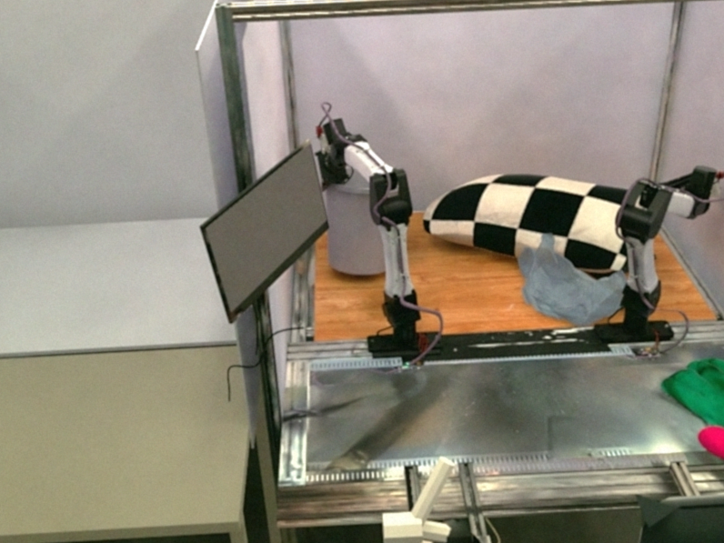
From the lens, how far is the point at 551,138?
2859 mm

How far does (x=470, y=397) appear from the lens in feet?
6.939

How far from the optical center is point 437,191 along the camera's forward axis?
2.947 meters

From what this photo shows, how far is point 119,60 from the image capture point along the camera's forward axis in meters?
2.662

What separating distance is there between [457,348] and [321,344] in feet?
1.204

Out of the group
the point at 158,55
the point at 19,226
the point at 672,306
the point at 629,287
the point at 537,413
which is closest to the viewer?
the point at 537,413

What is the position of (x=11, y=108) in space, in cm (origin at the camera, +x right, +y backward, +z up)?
(-111.7, -273.0, 51.9)

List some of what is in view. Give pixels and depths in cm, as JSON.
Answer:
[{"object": "crumpled grey-blue sheet", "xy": [576, 296], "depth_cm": 239.7}]

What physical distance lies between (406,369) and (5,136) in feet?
5.094

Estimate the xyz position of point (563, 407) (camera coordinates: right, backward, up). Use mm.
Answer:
(483, -2075, -325)

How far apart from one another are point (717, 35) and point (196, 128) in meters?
1.595

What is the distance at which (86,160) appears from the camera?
9.304 feet

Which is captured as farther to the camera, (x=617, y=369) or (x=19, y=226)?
(x=19, y=226)

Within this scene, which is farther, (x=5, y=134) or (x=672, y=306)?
(x=5, y=134)

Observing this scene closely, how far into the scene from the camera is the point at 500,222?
2571 millimetres

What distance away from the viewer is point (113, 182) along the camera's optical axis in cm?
288.2

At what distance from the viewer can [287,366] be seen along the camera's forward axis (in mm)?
2246
